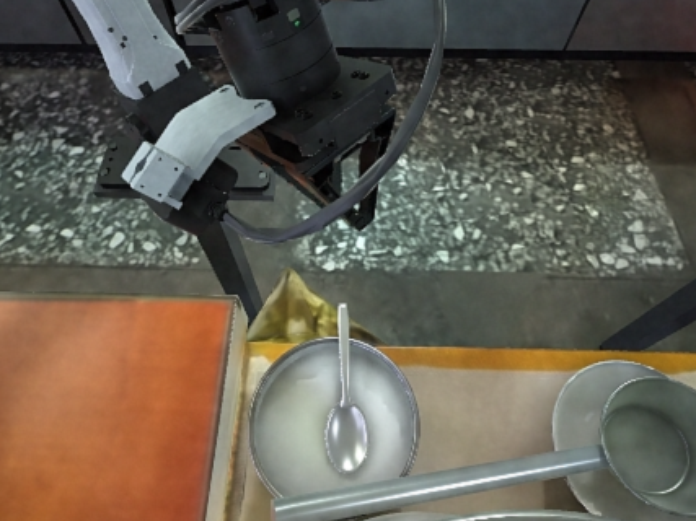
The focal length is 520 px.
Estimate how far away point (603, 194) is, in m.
1.46
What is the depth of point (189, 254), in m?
1.37
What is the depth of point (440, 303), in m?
1.30
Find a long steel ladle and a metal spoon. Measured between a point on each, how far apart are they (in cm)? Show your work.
Long steel ladle: at (675, 474), depth ~ 53.4 cm
Metal spoon: at (346, 451), depth ~ 50.0 cm
Offset across the image ~ 34.3 cm
Depth offset = 53.4 - 50.0 = 3.4 cm
Total distance = sqrt(offset across the image**2 + depth offset**2) = sqrt(34.3**2 + 3.4**2) = 34.5 cm
